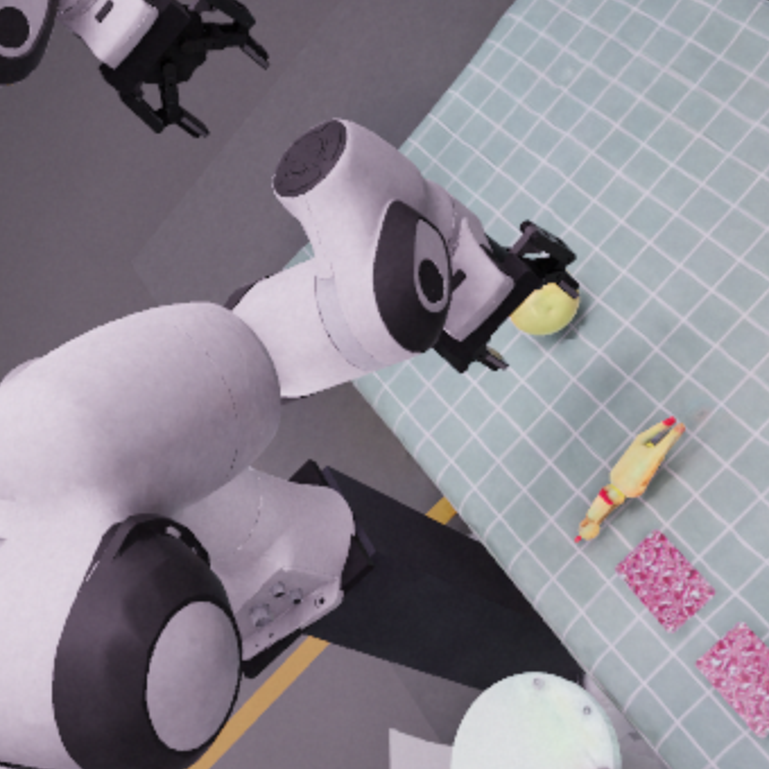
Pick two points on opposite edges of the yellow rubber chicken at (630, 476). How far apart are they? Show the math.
True size ≈ 14.0 cm
Edges: (588, 540), (671, 416)
Size in the image = sqrt((671 - 588)^2 + (540 - 416)^2) = 149 px
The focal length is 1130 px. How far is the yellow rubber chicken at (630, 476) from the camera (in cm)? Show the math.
Depth = focal length * true size / size in the image = 1130 * 14.0 / 149 = 106.2 cm
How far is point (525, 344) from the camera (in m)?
1.22
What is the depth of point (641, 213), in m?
1.18
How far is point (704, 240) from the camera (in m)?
1.12
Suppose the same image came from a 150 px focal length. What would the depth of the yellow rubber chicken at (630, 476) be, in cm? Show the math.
Depth = focal length * true size / size in the image = 150 * 14.0 / 149 = 14.1 cm
